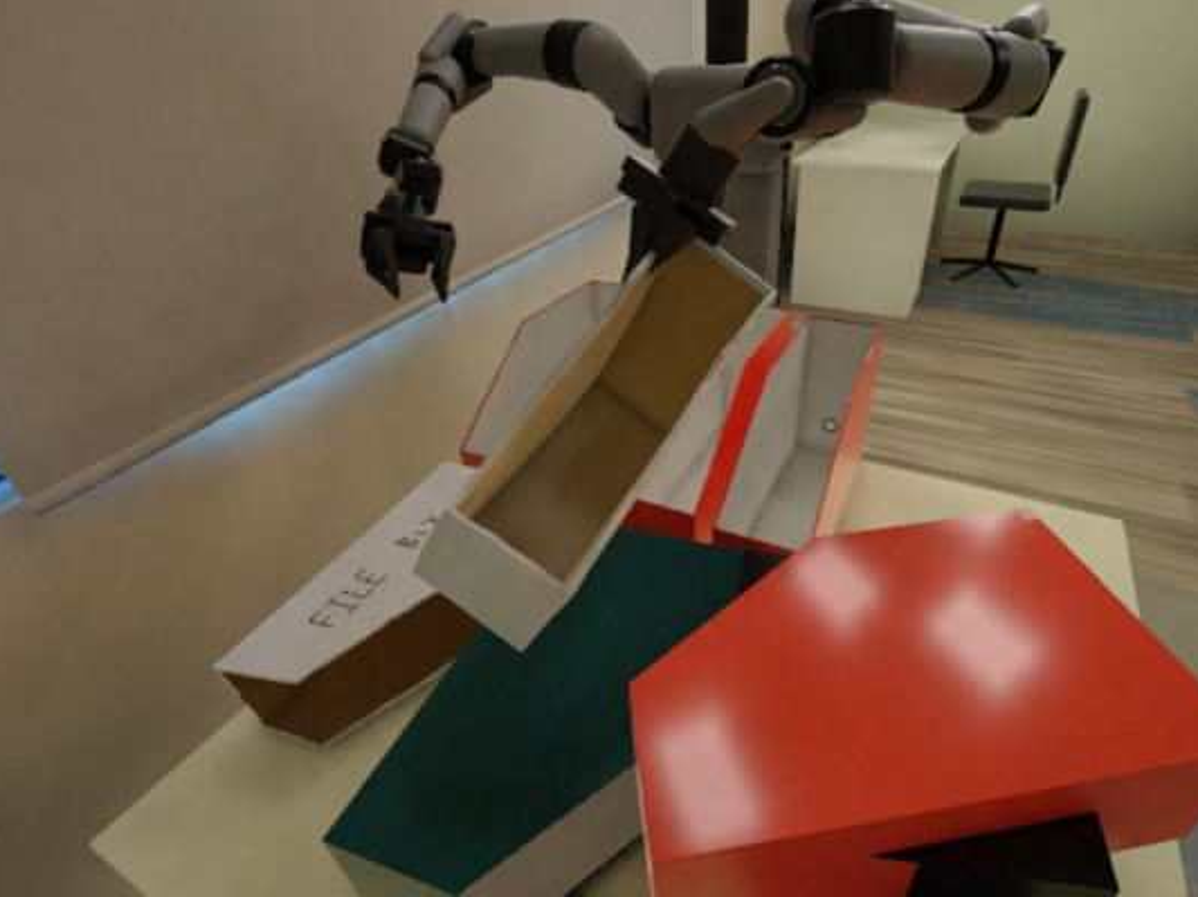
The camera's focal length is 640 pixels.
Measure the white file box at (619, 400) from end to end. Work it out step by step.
Real size ≈ 40.8 cm
Endpoints: (465, 611), (726, 254)
Size in pixels = √((726 − 465)² + (611 − 254)²) = 442 px
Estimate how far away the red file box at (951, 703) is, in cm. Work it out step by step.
Real size ≈ 39.4 cm
Endpoints: (634, 748), (1188, 670)
Size in pixels = √((1188 − 634)² + (748 − 670)²) = 559 px
Depth = focal length × real size / size in pixels = 640 × 39.4 / 559 = 45.1 cm
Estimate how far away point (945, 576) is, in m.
0.53
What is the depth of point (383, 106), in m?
1.22
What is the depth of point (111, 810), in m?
1.04
